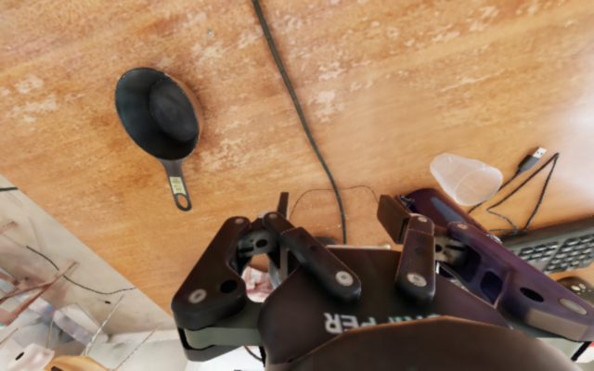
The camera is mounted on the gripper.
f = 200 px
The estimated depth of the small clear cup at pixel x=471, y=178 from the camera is 0.254 metres.
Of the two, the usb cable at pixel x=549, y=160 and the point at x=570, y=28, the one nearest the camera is the point at x=570, y=28.
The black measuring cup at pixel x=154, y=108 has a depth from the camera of 0.236 metres.
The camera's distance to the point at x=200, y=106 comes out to 0.234 metres.
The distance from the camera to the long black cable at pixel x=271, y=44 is 0.196 metres.
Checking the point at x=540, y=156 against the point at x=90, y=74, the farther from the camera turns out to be the point at x=540, y=156.
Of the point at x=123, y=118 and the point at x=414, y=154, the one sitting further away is the point at x=414, y=154.
